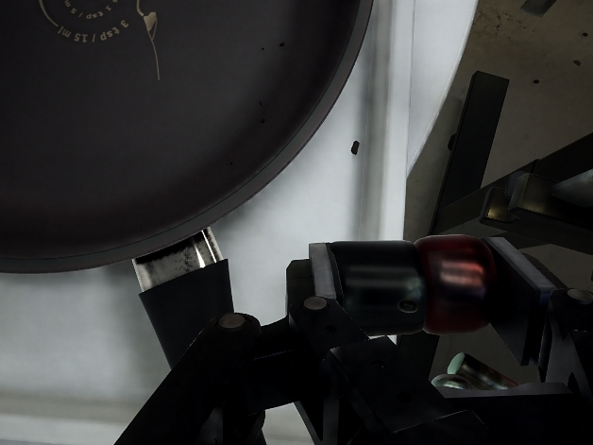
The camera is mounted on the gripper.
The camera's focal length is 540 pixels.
Prompt: What's the range from the camera to the spot at pixel (511, 158)? Answer in a sentence.
Response: It's roughly 1.062 m from the lens.

Prompt: how far apart the spot at pixel (150, 153) and the spot at pixel (229, 8)
Answer in a sentence.
Response: It comes to 0.094 m.

Prompt: For the spot at pixel (229, 8) and the spot at pixel (504, 353), which is farther from the camera? Answer in a sentence.
Response: My answer is the spot at pixel (504, 353).

Prompt: I want to know how far the spot at pixel (150, 153) is from the camera. Tell me briefly.
Response: Approximately 0.299 m.

